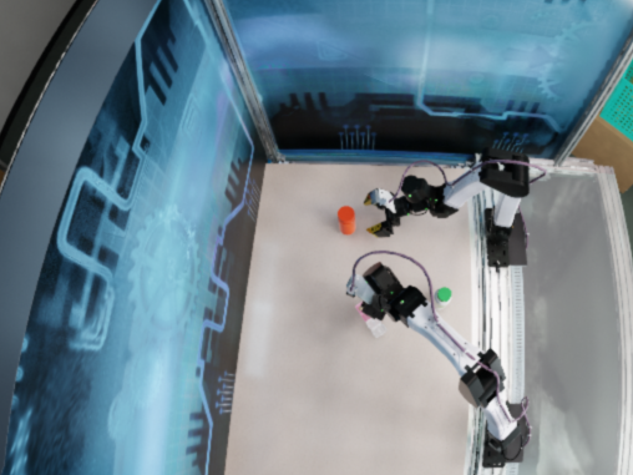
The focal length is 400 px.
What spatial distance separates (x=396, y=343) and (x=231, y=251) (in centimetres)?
54.8

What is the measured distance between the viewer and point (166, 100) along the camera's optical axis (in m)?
0.71

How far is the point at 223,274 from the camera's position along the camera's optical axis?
1064 millimetres

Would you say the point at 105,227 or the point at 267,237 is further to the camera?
the point at 267,237

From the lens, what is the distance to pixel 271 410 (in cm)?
110.8

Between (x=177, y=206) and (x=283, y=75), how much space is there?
52.2 cm

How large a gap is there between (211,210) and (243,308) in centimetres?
39.8

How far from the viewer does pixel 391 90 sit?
43.25 inches

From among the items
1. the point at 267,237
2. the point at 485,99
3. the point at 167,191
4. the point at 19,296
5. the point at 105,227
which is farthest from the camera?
the point at 267,237

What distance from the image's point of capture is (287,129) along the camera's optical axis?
1.32 metres

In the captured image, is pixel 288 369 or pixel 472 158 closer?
pixel 288 369

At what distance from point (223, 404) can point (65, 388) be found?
0.67 meters

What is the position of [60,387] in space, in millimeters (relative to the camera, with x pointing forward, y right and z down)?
(443, -343, 204)

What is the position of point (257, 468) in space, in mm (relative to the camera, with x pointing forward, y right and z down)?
(1046, -167, 678)

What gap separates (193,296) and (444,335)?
555 millimetres

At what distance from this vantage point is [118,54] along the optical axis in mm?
396

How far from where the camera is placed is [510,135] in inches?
47.92

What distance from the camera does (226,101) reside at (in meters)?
1.01

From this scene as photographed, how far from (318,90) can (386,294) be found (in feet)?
2.03

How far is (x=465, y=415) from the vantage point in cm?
103.9

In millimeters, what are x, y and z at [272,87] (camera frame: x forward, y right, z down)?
(1129, -128, -440)

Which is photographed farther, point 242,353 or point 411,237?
point 411,237

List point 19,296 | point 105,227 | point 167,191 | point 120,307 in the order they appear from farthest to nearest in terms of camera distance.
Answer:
point 167,191, point 120,307, point 105,227, point 19,296
